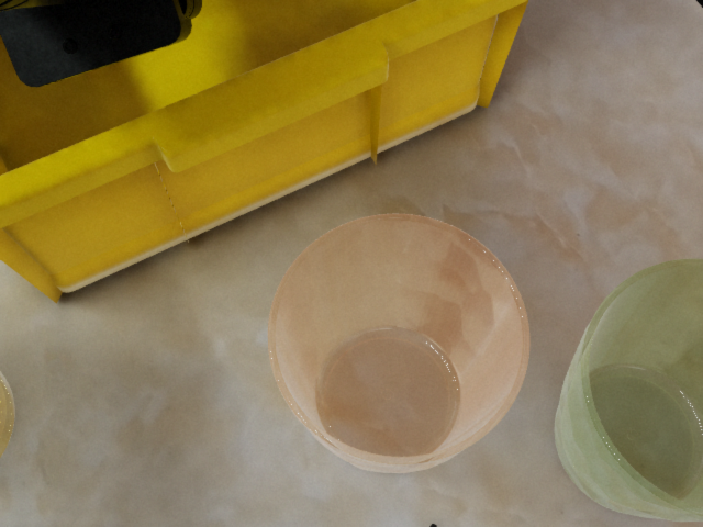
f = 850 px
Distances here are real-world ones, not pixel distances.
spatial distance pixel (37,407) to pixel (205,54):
18.4 centimetres.
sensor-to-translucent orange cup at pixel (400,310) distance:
34.7 centimetres.
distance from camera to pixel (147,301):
37.1 centimetres.
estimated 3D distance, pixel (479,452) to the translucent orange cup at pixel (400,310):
6.7 centimetres.
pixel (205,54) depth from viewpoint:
41.4 centimetres.
